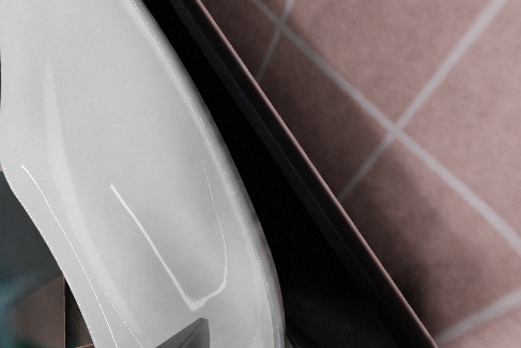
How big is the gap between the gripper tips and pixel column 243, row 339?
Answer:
It measures 0.025 m.
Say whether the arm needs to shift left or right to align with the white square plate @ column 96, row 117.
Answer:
I'm going with left.
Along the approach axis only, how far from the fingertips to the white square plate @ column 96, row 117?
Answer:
Approximately 0.105 m.
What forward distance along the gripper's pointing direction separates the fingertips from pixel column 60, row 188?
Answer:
Around 0.156 m forward.
